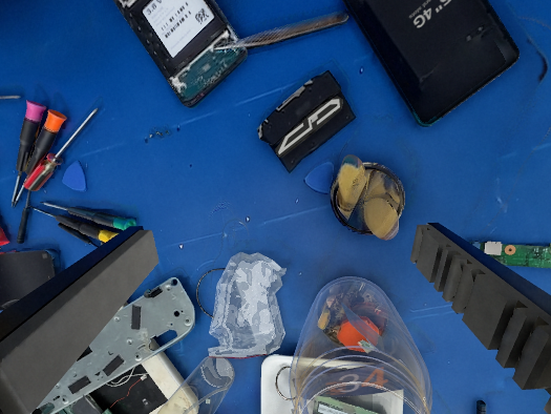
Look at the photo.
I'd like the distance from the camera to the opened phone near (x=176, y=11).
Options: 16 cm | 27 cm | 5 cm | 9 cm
27 cm
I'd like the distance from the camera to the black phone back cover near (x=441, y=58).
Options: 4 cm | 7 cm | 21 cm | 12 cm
21 cm
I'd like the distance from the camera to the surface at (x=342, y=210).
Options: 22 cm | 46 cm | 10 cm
22 cm
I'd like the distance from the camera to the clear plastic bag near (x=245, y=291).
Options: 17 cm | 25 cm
25 cm
